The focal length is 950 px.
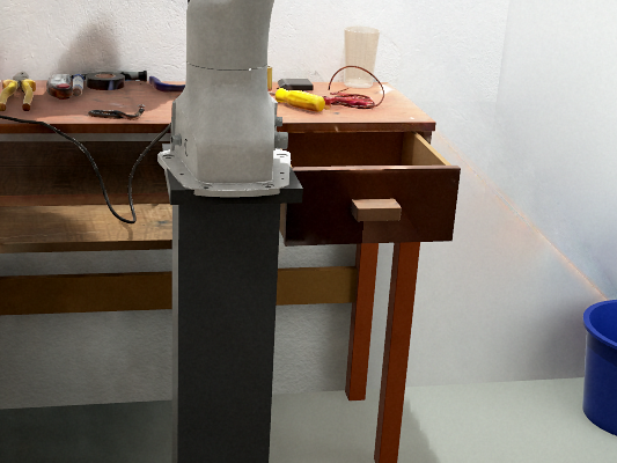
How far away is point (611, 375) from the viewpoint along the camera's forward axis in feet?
6.67

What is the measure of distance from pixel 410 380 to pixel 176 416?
35.20 inches

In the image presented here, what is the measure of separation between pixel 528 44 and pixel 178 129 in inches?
37.20

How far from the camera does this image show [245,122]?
1.23m

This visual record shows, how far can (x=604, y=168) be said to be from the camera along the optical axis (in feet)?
6.91

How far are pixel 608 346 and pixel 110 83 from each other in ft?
3.78

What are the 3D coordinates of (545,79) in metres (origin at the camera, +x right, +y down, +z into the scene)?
(0.497, -0.319, 2.001)

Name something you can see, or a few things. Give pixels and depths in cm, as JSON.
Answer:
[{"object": "large yellow screwdriver", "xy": [308, 98], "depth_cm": 166.3}, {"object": "yellow handled pliers", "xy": [21, 79], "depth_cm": 170.5}]

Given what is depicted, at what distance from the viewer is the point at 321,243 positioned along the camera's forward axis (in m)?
1.47

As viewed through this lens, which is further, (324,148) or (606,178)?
(606,178)

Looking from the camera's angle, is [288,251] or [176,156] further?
[288,251]

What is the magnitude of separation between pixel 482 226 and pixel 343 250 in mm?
315

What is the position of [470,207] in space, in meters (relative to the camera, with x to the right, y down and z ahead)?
(0.353, -0.052, 2.080)

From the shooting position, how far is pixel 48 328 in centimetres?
199.5

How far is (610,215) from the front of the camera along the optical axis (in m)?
2.15

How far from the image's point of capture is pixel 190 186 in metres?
1.21

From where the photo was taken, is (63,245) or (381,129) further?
(381,129)

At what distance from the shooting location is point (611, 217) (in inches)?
84.92
